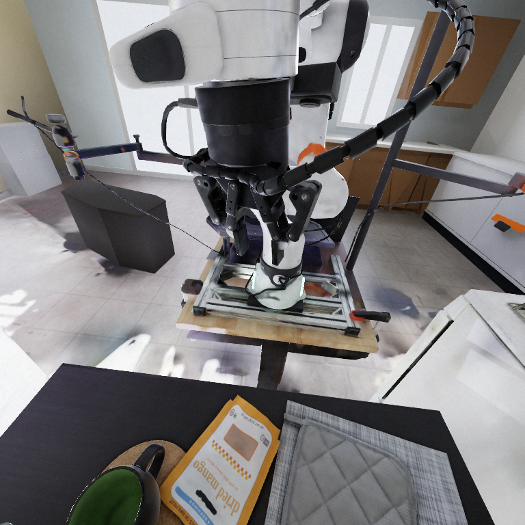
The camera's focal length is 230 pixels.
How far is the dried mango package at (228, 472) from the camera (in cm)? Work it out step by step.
Real size ~ 14.0 cm
Edges: (193, 445), (258, 496)
Size in pixels = sqrt((258 - 193)**2 + (496 - 445)**2) = 83 px
Depth = focal length * real size / size in pixels = 230 * 14.0 / 83 = 38.8 cm
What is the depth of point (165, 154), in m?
0.746
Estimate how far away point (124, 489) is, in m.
0.369
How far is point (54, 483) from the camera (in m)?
0.387
